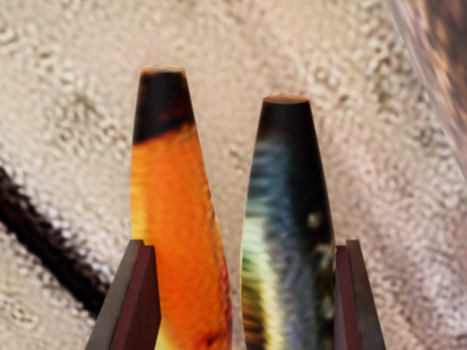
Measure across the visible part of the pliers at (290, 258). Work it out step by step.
Real size ≈ 2.5 cm
Opposite edges: (240, 258), (335, 258)
Size in the image = 335 - 240 = 95 px
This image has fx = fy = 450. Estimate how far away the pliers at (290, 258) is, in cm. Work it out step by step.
Distance from the camera = focal length × real size / size in the image = 450 × 2.5 / 95 = 11.8 cm
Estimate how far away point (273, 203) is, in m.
0.108
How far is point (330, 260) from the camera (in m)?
0.114
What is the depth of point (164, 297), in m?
0.123
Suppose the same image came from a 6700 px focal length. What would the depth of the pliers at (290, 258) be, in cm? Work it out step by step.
Distance from the camera = focal length × real size / size in the image = 6700 × 2.5 / 95 = 176.3 cm
